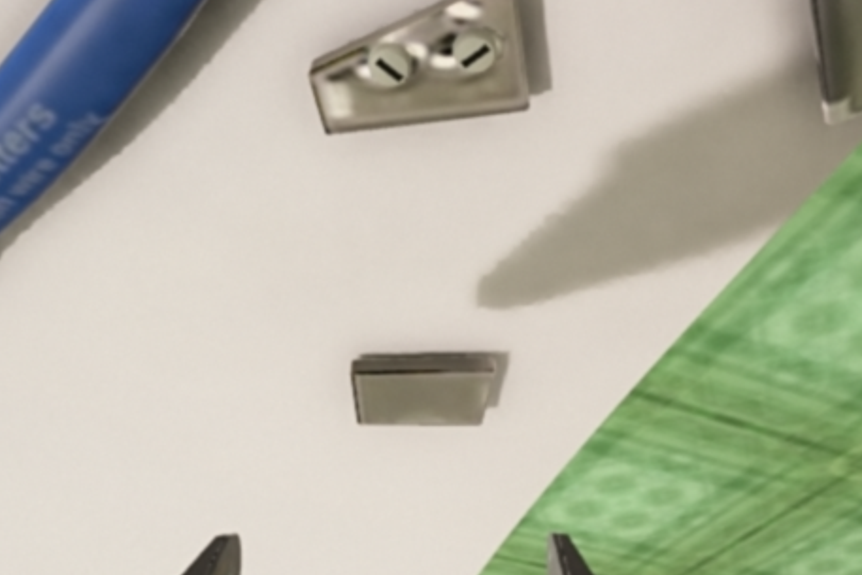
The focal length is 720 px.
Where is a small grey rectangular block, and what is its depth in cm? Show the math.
Pixel: (423, 379)
Edges: (353, 391), (489, 391)
Size in pixels = 489 − 353 = 136 px
True size ≈ 2.2 cm
Distance = focal length × true size / size in pixels = 720 × 2.2 / 136 = 11.6 cm
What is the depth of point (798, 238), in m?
0.464
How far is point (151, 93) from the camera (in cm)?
8.4
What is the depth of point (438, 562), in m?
0.170
